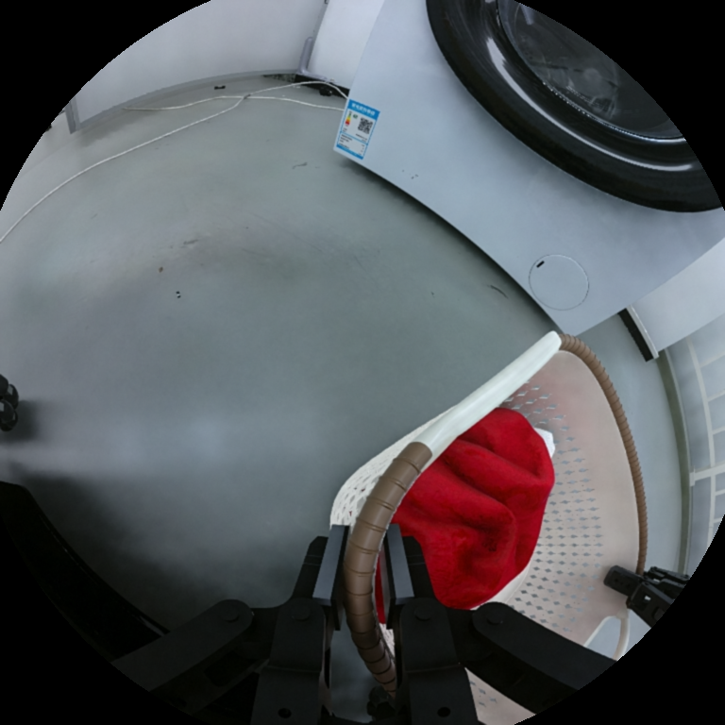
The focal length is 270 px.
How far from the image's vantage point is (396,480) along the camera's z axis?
74 millimetres

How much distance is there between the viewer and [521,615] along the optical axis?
39 millimetres

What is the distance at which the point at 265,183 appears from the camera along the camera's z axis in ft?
1.198

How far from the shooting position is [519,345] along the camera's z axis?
1.294 feet

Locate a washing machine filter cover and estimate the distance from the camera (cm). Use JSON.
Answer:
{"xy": [569, 284], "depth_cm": 34.5}

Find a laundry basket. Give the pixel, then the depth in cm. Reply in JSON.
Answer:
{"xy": [622, 518], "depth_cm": 13.5}

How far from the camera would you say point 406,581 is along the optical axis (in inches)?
2.36

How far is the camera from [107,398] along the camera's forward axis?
18.8cm

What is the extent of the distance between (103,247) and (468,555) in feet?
1.774

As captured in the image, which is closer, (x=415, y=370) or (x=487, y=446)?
(x=487, y=446)

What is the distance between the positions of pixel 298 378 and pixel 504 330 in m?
0.326

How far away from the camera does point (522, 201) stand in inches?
12.06

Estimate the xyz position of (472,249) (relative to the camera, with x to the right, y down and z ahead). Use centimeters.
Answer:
(21.0, -21.5, 45.7)

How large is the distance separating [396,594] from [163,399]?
25.7 cm

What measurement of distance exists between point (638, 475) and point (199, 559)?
0.390 meters

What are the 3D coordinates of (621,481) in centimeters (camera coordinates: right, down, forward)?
(22.3, 10.3, 14.0)

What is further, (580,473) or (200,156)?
(200,156)

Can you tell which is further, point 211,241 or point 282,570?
point 211,241

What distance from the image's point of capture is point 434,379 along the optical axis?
0.314m
